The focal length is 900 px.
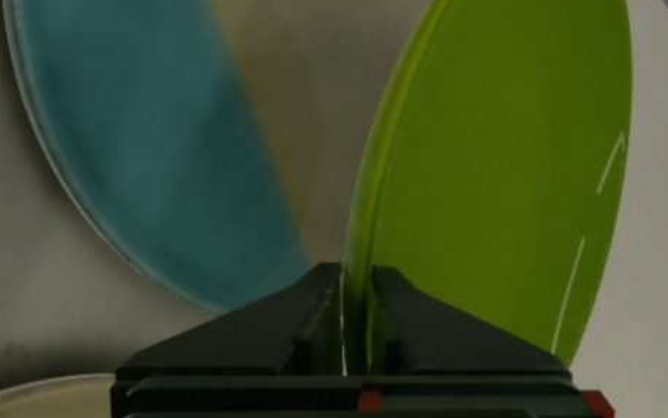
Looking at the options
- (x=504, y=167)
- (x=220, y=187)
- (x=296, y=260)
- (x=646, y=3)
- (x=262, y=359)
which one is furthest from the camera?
(x=646, y=3)

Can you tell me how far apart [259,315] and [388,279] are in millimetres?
39

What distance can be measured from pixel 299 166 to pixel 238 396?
7.14 inches

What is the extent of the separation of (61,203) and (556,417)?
17.4 centimetres

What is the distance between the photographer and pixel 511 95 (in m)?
0.24

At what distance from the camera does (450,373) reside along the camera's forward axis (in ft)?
0.39

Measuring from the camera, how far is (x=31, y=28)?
0.22 meters

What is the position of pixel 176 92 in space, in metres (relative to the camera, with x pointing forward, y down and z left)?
(0.254, -0.032, 0.044)

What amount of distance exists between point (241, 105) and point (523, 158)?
8.4 centimetres

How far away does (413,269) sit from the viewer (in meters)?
0.22

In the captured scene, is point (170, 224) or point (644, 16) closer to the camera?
point (170, 224)

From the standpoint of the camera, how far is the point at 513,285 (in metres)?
0.27

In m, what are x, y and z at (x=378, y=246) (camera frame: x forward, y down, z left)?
(0.200, 0.008, -0.010)

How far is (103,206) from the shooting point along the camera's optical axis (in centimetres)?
24.2

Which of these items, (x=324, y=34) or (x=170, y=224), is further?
(x=324, y=34)

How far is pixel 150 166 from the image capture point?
252mm

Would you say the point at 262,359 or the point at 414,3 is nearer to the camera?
the point at 262,359

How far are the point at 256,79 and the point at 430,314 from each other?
141mm

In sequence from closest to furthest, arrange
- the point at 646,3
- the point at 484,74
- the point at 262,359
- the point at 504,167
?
1. the point at 262,359
2. the point at 484,74
3. the point at 504,167
4. the point at 646,3

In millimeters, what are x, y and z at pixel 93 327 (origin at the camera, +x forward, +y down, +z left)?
(259, 34, 68)

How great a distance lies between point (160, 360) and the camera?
4.86 inches

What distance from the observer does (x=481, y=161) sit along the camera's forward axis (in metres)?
0.23

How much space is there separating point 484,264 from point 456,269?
0.02 metres
